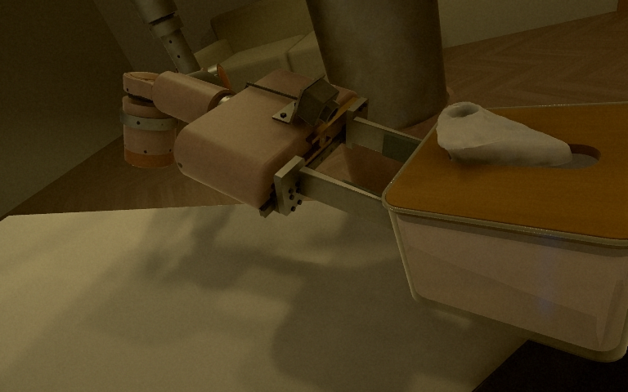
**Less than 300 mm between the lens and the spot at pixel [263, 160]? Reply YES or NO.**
YES.

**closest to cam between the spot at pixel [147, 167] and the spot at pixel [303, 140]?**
spot at pixel [303, 140]

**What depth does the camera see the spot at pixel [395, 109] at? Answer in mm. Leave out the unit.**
441

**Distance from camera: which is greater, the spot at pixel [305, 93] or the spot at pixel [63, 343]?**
spot at pixel [63, 343]

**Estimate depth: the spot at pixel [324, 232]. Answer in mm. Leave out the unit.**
384

